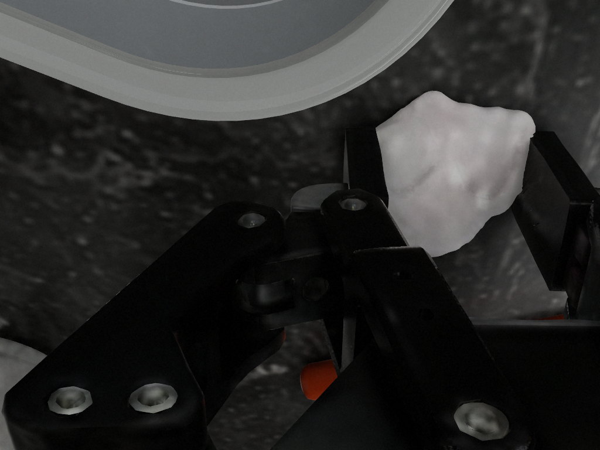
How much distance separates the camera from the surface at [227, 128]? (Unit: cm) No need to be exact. 17
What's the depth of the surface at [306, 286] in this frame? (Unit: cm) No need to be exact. 13
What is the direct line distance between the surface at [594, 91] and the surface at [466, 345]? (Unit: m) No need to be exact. 0.10
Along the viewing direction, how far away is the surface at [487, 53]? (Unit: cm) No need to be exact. 15
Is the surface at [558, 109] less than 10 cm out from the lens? no
